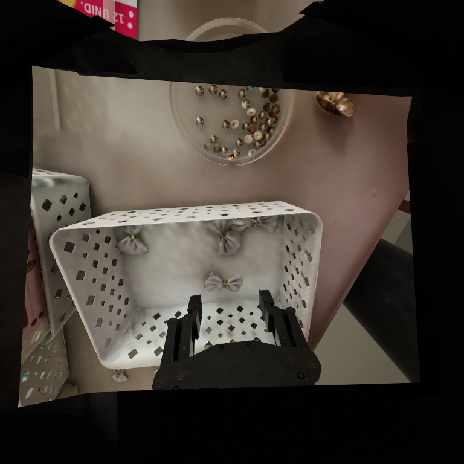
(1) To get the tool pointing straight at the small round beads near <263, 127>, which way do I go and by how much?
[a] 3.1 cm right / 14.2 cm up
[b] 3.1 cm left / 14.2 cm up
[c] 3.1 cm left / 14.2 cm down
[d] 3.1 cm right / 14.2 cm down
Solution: [a]
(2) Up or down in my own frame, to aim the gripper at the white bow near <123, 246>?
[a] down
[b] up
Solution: [b]
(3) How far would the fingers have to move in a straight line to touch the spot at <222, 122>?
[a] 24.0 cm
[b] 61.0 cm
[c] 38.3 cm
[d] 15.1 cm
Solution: [d]
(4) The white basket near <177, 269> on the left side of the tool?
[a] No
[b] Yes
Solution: [b]
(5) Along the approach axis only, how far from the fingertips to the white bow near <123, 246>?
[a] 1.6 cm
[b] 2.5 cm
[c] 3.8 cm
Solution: [c]
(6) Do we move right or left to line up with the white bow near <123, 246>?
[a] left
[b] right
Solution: [a]
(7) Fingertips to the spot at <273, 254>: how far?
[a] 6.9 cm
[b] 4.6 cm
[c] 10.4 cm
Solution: [a]
